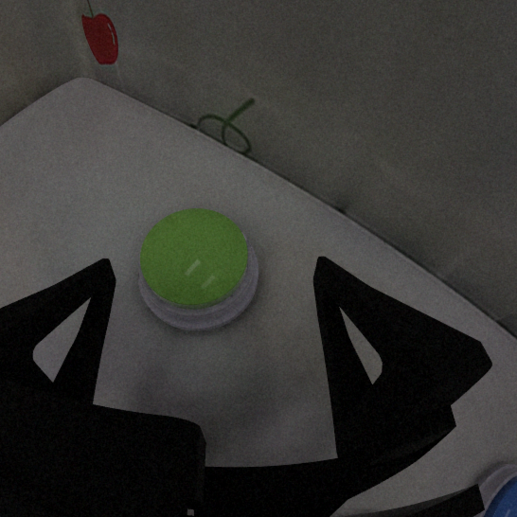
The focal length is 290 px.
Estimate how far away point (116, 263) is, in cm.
21.5
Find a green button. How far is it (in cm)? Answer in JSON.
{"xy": [215, 281], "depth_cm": 16.7}
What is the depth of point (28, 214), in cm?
24.2
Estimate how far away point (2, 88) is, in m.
0.314
